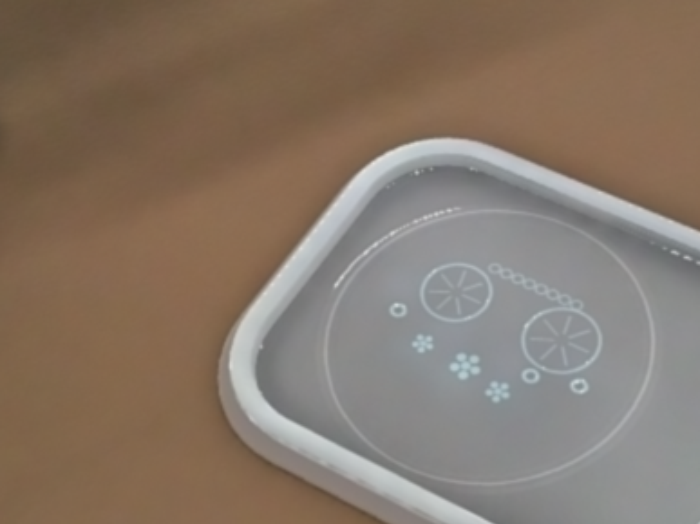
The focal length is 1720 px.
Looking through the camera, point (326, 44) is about 543 mm away.
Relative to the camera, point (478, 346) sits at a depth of 466 mm.
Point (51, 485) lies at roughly 459 mm from the camera.
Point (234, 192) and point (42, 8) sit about 108 mm from each other.
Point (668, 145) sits 502 mm from the camera.
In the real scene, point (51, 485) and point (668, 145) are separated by 201 mm, point to point.
